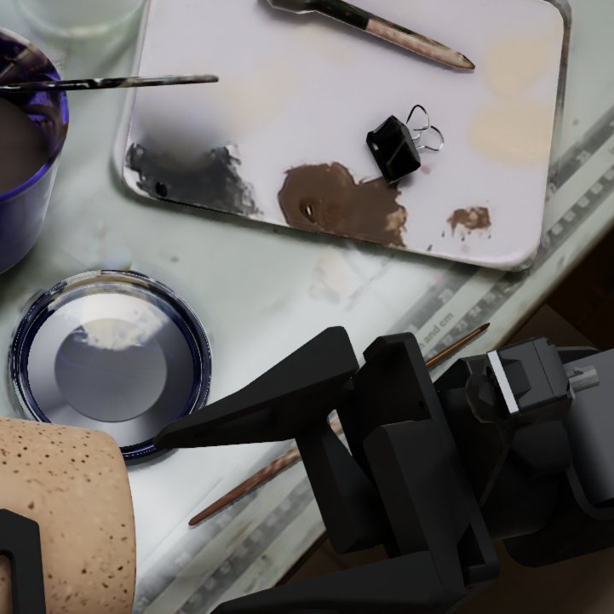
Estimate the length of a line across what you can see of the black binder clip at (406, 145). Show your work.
Actual span ≈ 2.8 cm
Endpoints: (390, 115), (419, 167)
Span in pixels = √((419 − 390)² + (167 − 115)²) = 60 px
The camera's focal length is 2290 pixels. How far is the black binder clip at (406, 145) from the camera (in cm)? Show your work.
Distance = focal length × actual span / span in pixels = 2290 × 2.8 / 60 = 106.9 cm
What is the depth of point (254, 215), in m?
1.041
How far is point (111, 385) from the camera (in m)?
1.004
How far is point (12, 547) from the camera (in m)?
0.754
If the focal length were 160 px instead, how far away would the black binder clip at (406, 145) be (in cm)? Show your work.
Distance = focal length × actual span / span in pixels = 160 × 2.8 / 60 = 7.5 cm
